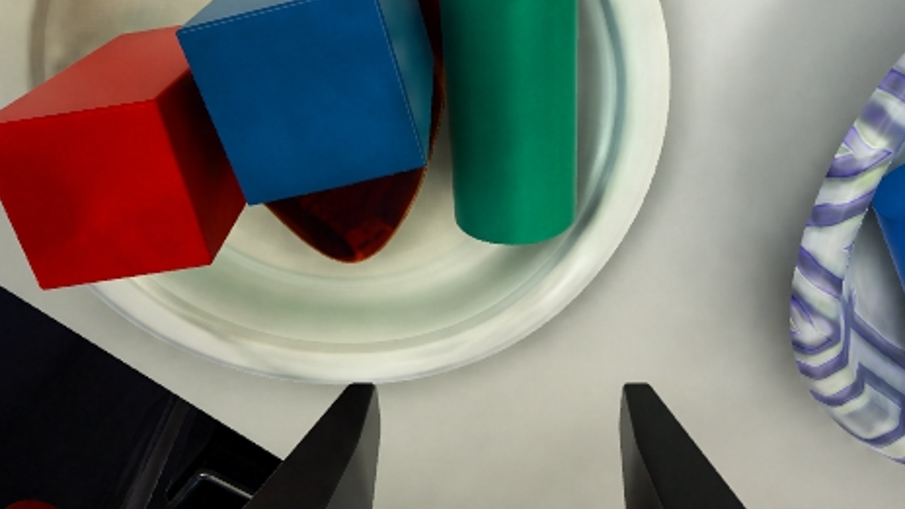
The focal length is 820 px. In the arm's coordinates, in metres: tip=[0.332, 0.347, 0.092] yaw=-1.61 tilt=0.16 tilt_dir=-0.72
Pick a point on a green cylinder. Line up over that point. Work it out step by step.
Green cylinder: at (500, 182)
Going straight down, the gripper lands at: (478, 233)
Gap right in the picture ≈ 0.005 m
Gap up in the picture ≈ 0.014 m
Picture right, in the arm's axes = (cos(yaw), sin(yaw)) = (cos(-1.61), sin(-1.61)) = (-0.039, -0.999)
Picture up, in the arm's axes = (-sin(yaw), cos(yaw)) = (0.999, -0.039)
Move = gap right × picture right + gap up × picture up = 0.005 × (-0.039, -0.999) + 0.014 × (0.999, -0.039) = (0.014, -0.006) m
Target = tip + move = (0.332, 0.347) + (0.014, -0.006) = (0.346, 0.341) m
Length of the move = √(0.014² + (-0.006)²) = 0.015 m
Lined up already (within 0.02 m)? 0.015 < 0.02, so yes
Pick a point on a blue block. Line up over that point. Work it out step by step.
Blue block: at (334, 14)
Going straight down, the gripper lands at: (478, 233)
Gap right in the picture ≈ -0.021 m
Gap up in the picture ≈ 0.060 m
Picture right, in the arm's axes = (cos(yaw), sin(yaw)) = (cos(-1.61), sin(-1.61)) = (-0.039, -0.999)
Picture up, in the arm's axes = (-sin(yaw), cos(yaw)) = (0.999, -0.039)
Move = gap right × picture right + gap up × picture up = -0.021 × (-0.039, -0.999) + 0.060 × (0.999, -0.039) = (0.061, 0.019) m
Target = tip + move = (0.332, 0.347) + (0.061, 0.019) = (0.393, 0.366) m
Length of the move = √(0.061² + 0.019²) = 0.064 m
Lined up already (within 0.02 m)? 0.064 ≥ 0.02, so no
